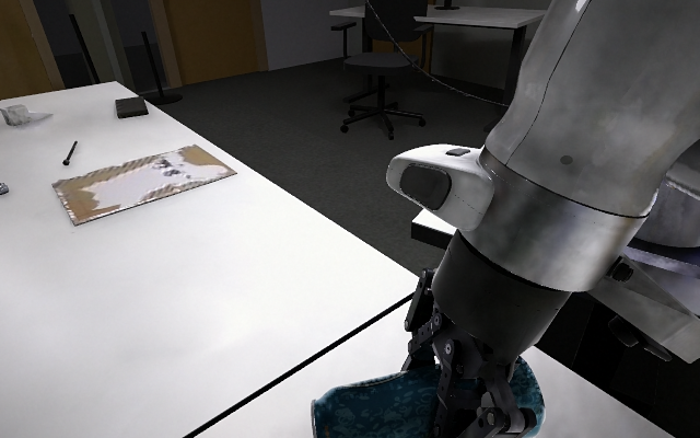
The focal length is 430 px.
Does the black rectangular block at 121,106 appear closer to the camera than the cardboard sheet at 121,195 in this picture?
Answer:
Nope
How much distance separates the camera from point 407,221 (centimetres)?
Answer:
207.7 cm
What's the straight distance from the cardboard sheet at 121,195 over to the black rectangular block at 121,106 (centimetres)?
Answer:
57.8 cm
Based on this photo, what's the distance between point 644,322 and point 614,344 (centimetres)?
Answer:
53.3 cm
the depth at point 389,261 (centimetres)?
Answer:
61.1 cm
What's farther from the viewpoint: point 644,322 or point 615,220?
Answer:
Point 644,322
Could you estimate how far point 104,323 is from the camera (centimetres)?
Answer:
51.8 cm
